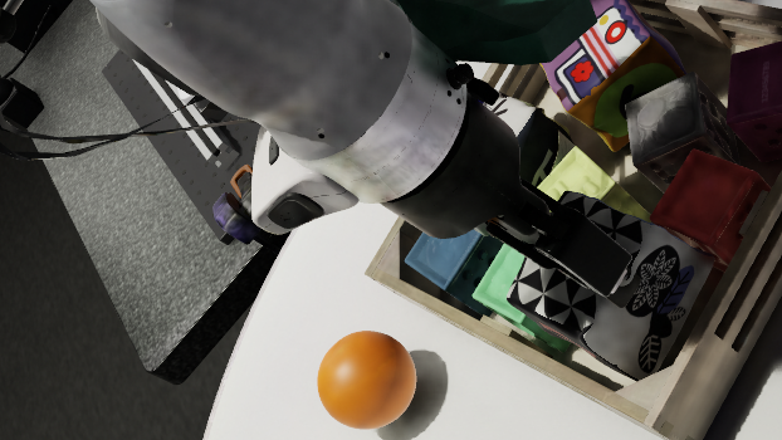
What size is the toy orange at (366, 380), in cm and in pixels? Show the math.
Actual span ≈ 7.1 cm
Endpoints: (366, 330), (366, 429)
Span in pixels = 429 - 330 = 99 px
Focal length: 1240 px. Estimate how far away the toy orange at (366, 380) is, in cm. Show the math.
Depth = focal length * actual span / span in pixels = 1240 * 7.1 / 99 = 88.9 cm
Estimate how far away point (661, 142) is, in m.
0.813
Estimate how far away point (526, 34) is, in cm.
60.1
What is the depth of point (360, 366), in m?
0.870
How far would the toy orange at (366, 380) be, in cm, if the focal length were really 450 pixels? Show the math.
Depth = focal length * actual span / span in pixels = 450 * 7.1 / 99 = 32.3 cm
